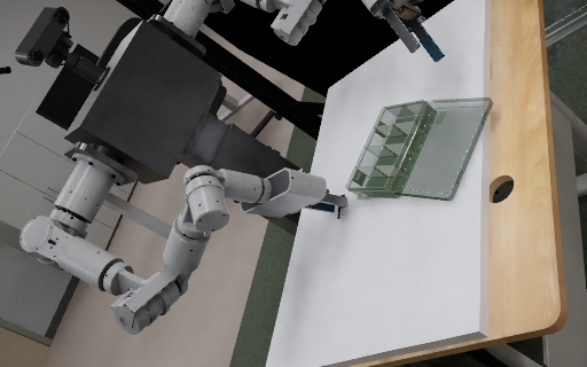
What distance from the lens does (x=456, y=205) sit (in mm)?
984

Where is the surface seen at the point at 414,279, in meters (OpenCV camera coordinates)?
(0.195, 0.154, 0.974)

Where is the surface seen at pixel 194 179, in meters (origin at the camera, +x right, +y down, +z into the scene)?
(-0.168, -0.007, 1.022)

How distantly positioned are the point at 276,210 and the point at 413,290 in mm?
334

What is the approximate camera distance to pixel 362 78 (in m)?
1.495

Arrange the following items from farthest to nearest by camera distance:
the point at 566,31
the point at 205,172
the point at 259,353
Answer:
the point at 259,353, the point at 566,31, the point at 205,172

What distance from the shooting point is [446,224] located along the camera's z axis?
98.1cm

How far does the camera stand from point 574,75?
6.328 feet

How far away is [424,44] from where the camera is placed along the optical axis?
44.38 inches

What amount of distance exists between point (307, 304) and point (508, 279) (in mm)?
437

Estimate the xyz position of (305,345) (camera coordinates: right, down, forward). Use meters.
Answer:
(0.022, 0.298, 1.112)

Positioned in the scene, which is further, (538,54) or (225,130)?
(225,130)

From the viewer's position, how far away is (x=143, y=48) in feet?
4.654

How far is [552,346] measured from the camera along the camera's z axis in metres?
1.044

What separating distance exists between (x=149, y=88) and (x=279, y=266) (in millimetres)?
1559

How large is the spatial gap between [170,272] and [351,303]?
356mm

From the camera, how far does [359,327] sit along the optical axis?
101.9 cm

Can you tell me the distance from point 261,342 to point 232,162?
1300 mm

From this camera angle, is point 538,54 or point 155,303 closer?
point 538,54

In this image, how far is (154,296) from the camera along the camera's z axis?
1.121 m

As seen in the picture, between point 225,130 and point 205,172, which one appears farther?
point 225,130

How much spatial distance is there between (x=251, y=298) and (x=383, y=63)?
1708 mm

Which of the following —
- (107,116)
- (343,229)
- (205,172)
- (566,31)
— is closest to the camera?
(205,172)
